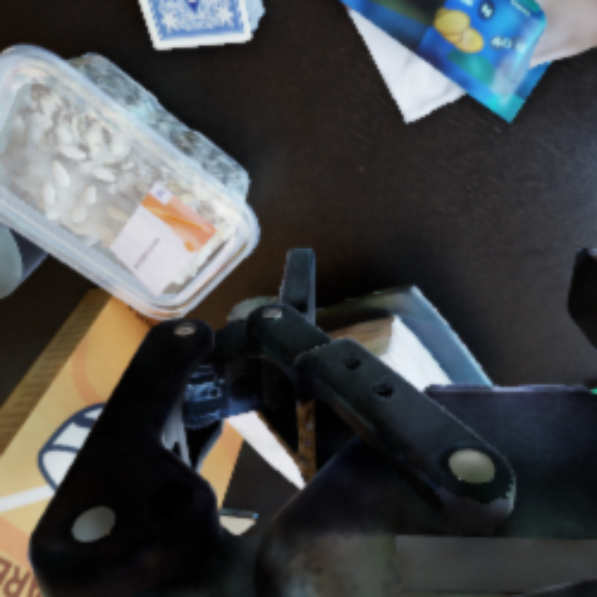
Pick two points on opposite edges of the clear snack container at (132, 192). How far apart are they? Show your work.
Physical size ≈ 13.6 cm
Edge pixels: (57, 257), (158, 102)
Apparent size = √((158 - 57)² + (257 - 102)²) = 185 px
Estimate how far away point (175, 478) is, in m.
0.08
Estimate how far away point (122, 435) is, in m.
0.09
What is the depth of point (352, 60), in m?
0.33
